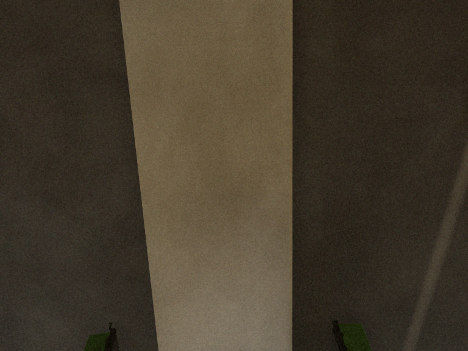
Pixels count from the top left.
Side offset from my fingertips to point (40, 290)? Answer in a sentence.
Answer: The arm's lateral step to align the jaws with point (40, 290) is 7.2 cm to the left.
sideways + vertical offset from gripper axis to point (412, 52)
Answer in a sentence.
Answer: To center point (412, 52) on the tool axis, the gripper moves 5.8 cm to the right and 8.7 cm up.
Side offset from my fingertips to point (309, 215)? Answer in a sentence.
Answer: The arm's lateral step to align the jaws with point (309, 215) is 3.0 cm to the right.
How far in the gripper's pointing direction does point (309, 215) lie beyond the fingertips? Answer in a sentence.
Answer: Ignoring sideways offset, point (309, 215) is ahead of the fingertips along the approach axis by 3.0 cm.
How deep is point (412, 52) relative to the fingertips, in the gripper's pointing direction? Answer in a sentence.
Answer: For the fingertips to be even with point (412, 52), the arm must advance 2.7 cm.
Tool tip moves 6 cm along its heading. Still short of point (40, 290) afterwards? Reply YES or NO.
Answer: NO
